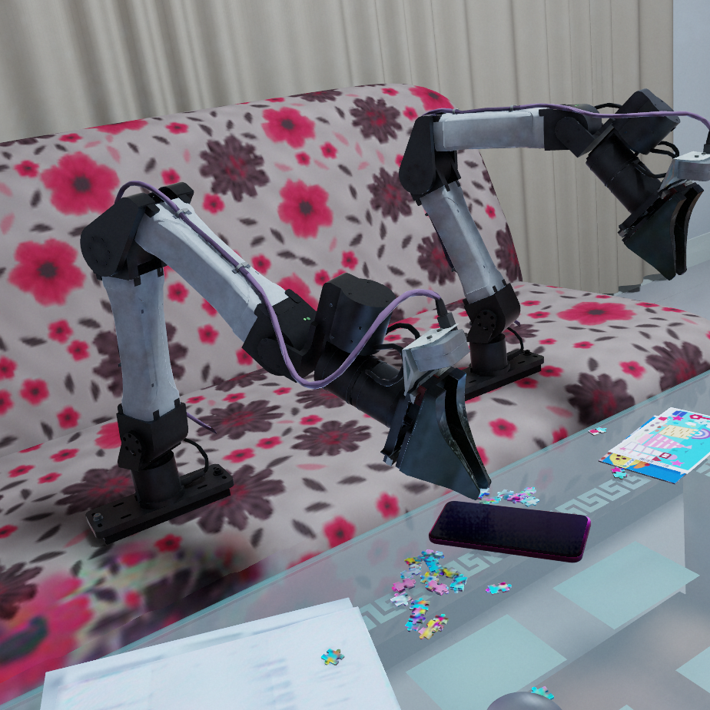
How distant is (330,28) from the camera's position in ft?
6.615

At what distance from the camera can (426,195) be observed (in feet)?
4.136

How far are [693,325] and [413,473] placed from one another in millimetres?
961

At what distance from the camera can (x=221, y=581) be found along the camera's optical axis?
982mm

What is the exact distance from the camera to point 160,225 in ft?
2.783

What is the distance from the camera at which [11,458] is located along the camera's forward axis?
1331 millimetres

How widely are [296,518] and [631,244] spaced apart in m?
0.604

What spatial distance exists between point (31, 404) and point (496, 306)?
0.831 metres

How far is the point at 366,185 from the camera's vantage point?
1758mm

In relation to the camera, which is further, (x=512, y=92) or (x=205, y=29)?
(x=512, y=92)

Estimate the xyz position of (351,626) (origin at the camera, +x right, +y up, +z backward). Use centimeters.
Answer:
(-0.4, -27.0, -77.1)

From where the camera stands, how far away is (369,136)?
1.793 m

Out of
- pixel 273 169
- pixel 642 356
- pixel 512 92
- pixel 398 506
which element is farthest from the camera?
pixel 512 92

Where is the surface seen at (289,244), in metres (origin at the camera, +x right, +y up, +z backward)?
(-0.141, 0.236, -1.646)

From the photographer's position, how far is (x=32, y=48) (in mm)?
1644

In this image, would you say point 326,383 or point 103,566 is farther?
point 103,566

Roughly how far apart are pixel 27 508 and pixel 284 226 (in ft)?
2.579

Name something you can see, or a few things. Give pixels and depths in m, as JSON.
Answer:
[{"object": "seaside scene picture card", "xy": [698, 432], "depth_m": 1.036}, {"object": "black phone", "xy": [571, 529], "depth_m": 0.859}, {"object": "blue picture card", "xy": [649, 469], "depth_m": 0.969}]
